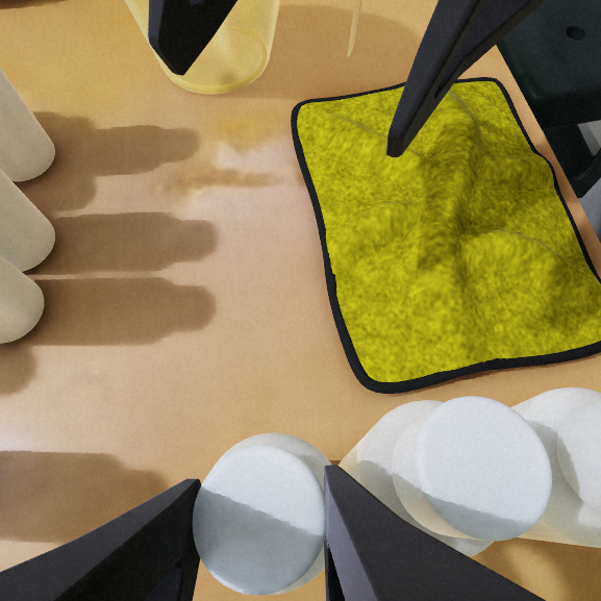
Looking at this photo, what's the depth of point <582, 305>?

~8.8 inches

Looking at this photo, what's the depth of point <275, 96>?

~11.7 inches

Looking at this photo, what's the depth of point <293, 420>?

~8.4 inches

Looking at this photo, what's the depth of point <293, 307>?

~9.3 inches

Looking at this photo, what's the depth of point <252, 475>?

~3.2 inches

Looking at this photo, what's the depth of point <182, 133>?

~11.2 inches

